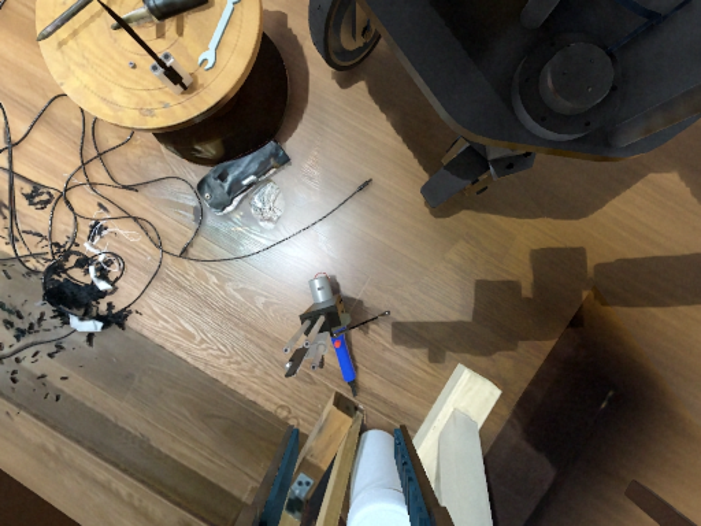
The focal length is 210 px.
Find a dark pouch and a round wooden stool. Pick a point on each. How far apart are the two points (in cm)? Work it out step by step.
Dark pouch: at (229, 192), depth ≈ 45.9 cm
Round wooden stool: at (218, 118), depth ≈ 46.6 cm
Difference across the image ≈ 16.8 cm
Depth difference = 46.6 - 45.9 = 0.7 cm
Total distance = √(difference across the image² + depth difference²) = √(16.8² + 0.7²) = 16.8 cm
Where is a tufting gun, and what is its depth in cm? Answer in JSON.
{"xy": [333, 323], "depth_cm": 33.7}
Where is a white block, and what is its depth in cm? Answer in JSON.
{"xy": [163, 69], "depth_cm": 28.8}
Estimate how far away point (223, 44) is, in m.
0.32
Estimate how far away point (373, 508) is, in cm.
32.0
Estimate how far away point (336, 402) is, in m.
0.44
